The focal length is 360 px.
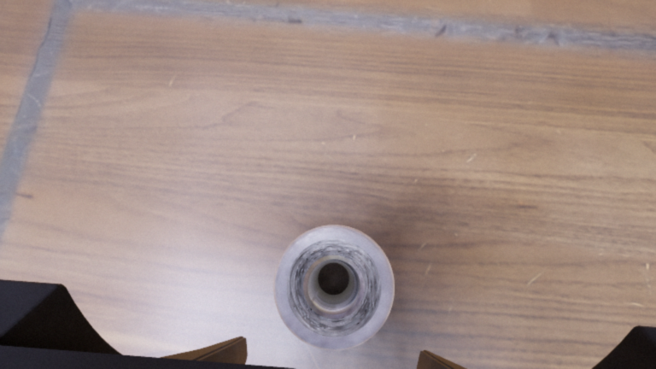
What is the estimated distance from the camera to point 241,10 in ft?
0.93

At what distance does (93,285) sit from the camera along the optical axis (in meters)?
0.24

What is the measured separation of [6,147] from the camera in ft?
0.86

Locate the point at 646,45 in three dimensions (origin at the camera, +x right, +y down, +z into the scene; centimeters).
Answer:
(23.9, -10.4, 27.3)

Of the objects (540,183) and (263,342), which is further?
(540,183)

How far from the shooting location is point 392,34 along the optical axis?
278 mm

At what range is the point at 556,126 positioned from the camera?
259mm

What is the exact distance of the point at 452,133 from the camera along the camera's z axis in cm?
25.9

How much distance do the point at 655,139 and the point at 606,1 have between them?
115 mm

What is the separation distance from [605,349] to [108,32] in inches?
16.22

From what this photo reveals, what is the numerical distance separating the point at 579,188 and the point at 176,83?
0.975ft

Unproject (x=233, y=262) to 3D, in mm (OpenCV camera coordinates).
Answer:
(-63, 52, 241)

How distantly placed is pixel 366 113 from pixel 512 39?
0.415ft

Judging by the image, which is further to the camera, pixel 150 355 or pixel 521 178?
pixel 521 178

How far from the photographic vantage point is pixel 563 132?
258mm

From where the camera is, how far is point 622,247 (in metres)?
0.24

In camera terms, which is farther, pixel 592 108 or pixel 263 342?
pixel 592 108
